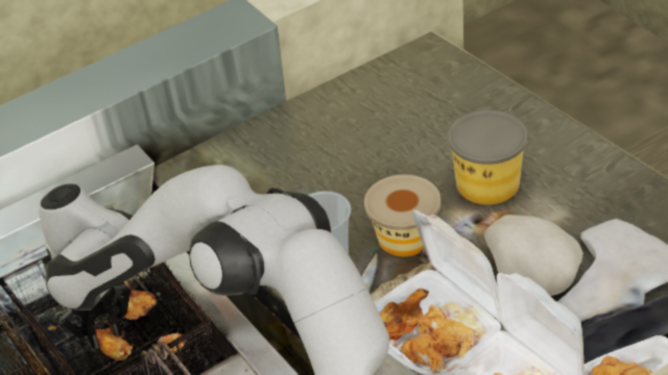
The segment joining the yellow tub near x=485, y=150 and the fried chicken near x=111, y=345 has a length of 0.79 m.
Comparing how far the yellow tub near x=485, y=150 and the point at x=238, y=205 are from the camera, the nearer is the point at x=238, y=205.
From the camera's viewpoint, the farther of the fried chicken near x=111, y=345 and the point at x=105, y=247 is the fried chicken near x=111, y=345.
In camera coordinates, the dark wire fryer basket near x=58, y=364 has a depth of 2.35 m.
